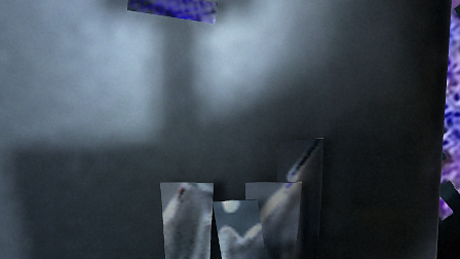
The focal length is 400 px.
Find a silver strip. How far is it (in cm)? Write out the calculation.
Location: (182, 251)
Edge pixels: (164, 242), (210, 242)
Size in the image = 210 − 164 = 46 px
Real size ≈ 1.5 cm
Depth = focal length × real size / size in the image = 400 × 1.5 / 46 = 13.0 cm
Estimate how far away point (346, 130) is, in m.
0.119
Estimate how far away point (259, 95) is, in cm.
11.5
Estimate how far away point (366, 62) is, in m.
0.112
